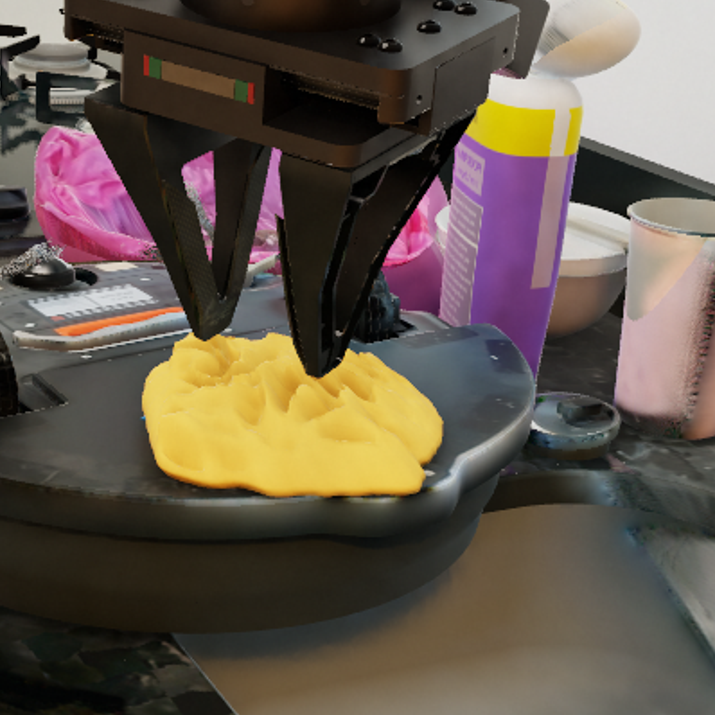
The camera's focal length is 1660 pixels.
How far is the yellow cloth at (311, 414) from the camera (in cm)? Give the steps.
Physical size ≈ 13.0 cm
Endpoints: (144, 414), (438, 414)
Size in the image = 438 - 144 = 294 px
Depth = focal length · physical size / size in the image = 1660 · 13.0 / 294 = 73.4 cm
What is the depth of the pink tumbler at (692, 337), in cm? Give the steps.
Physical size ≈ 13.6 cm
Endpoints: (685, 439), (702, 199)
Size in the image = √((702 - 685)² + (439 - 199)²) = 241 px
Depth = focal length · physical size / size in the image = 1660 · 13.6 / 241 = 93.7 cm
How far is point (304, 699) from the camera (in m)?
0.86
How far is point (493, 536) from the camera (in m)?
0.88
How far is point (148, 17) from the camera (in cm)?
41.2
